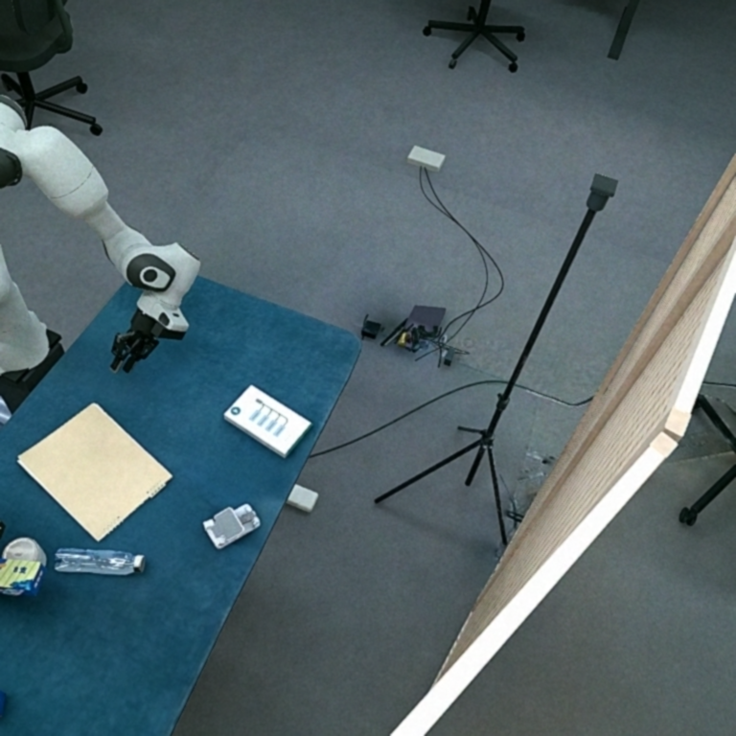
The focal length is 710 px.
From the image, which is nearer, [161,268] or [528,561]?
[528,561]

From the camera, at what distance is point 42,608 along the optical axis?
4.855 ft

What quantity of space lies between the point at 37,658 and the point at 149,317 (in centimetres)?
76.0

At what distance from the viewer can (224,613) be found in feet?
4.950

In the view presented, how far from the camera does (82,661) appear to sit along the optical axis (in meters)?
1.427

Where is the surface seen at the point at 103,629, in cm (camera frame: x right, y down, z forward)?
(-54.8, 54.0, 146.7)

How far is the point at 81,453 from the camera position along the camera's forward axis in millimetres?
1689

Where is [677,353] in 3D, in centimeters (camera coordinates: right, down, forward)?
(41.0, -2.0, 94.2)

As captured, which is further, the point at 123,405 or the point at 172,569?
the point at 123,405

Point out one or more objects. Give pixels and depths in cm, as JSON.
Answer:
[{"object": "black tripod", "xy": [601, 194], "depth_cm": 145.2}, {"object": "folding screen", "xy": [669, 360], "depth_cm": 97.5}, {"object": "flat beige stationery", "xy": [106, 485], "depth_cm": 164.9}, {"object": "white phone stand", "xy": [224, 530], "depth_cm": 157.8}, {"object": "slim blue cookie box", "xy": [20, 575], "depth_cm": 134.2}, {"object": "white box", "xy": [257, 419], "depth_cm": 177.3}]

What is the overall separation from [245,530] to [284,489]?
136 millimetres

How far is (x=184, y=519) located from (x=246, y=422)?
0.282 meters

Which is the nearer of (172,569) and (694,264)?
(694,264)

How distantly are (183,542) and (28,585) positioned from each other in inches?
13.49

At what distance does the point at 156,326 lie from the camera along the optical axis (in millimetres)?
1652

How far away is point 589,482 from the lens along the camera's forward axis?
1101mm

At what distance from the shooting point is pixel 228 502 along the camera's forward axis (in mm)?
1657

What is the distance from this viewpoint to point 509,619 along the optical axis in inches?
20.91
